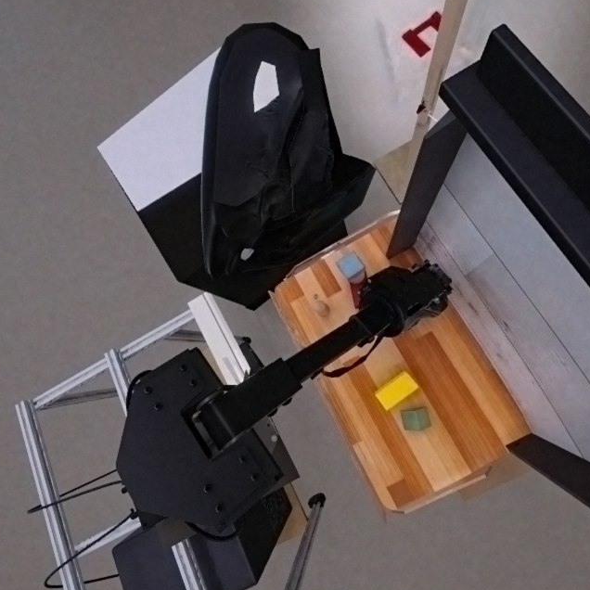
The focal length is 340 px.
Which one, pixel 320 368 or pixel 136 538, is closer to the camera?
pixel 320 368

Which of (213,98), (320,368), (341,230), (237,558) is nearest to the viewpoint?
(320,368)

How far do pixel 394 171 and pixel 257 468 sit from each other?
44.35 inches

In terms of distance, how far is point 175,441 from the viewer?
204mm

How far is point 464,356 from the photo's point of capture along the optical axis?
0.53m

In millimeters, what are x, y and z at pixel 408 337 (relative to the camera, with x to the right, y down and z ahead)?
(184, 68, 552)

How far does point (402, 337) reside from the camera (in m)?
0.55

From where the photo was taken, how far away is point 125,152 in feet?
2.58

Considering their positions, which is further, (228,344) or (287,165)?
(287,165)

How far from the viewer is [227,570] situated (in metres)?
0.62

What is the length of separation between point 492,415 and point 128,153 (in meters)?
0.89

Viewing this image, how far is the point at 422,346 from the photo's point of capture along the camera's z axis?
546 millimetres

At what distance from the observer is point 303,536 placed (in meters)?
0.80

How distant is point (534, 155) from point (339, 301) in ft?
1.30

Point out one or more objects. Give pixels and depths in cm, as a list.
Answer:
- blue cube (350, 273): 46.7 cm
- yellow block (399, 389): 51.6 cm

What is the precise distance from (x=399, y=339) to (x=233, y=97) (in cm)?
57.9

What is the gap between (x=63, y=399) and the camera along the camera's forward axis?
75.6 cm

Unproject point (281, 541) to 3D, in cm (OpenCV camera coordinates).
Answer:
(-3.3, 62.7, 88.7)
